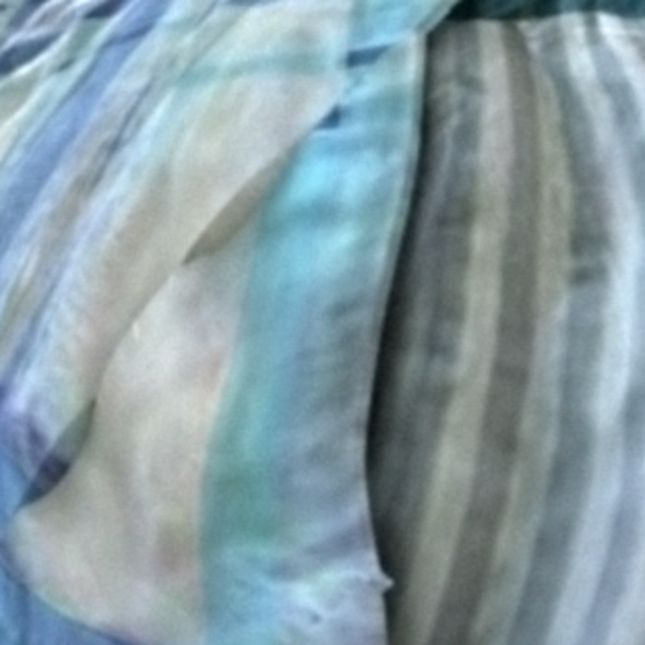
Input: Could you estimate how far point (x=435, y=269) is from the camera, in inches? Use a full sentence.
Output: The distance from the camera to point (x=435, y=269) is 5 in.
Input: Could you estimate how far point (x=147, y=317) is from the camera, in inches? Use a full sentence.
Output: The distance from the camera to point (x=147, y=317) is 5 in.
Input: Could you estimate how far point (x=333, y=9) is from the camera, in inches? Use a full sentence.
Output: The distance from the camera to point (x=333, y=9) is 7 in.
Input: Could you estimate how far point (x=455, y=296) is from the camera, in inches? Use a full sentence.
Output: The distance from the camera to point (x=455, y=296) is 5 in.
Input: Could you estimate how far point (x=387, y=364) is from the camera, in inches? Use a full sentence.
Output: The distance from the camera to point (x=387, y=364) is 5 in.
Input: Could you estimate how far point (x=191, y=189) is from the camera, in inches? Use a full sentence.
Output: The distance from the camera to point (x=191, y=189) is 6 in.
